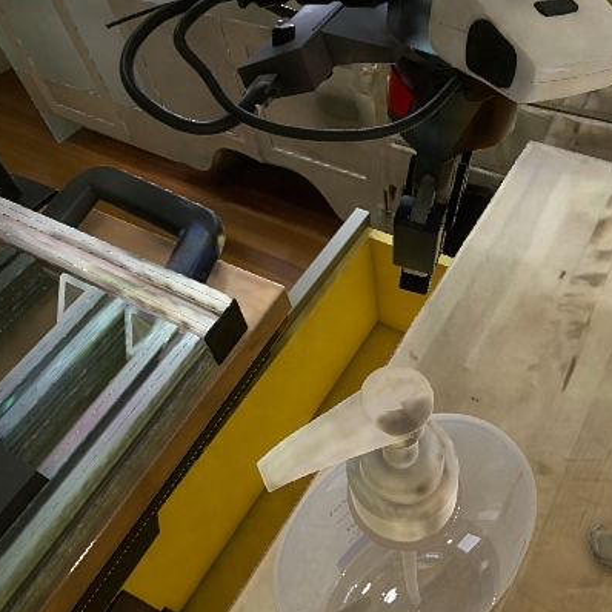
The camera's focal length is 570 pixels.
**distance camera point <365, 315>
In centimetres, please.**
68.6

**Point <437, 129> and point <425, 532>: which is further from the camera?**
point <437, 129>

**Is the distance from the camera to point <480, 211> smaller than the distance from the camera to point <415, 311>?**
no

